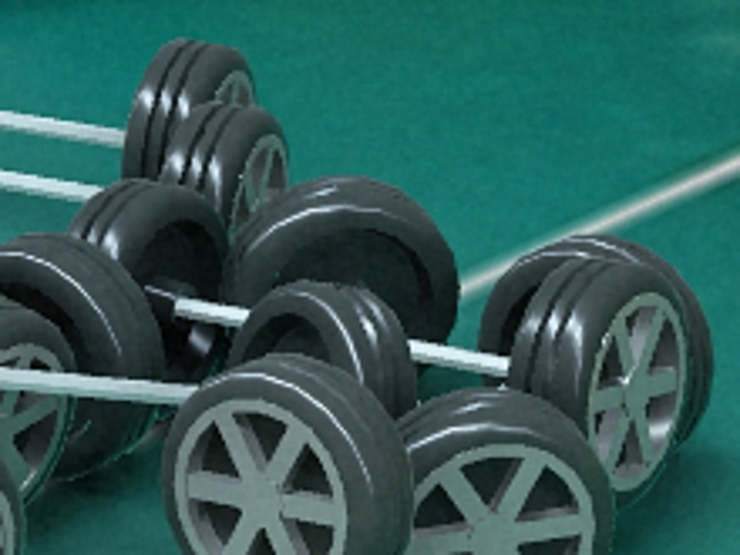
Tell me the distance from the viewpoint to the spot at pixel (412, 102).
48.7 cm.
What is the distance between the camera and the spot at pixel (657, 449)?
38.8 cm.
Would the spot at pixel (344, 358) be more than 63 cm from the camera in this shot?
No.
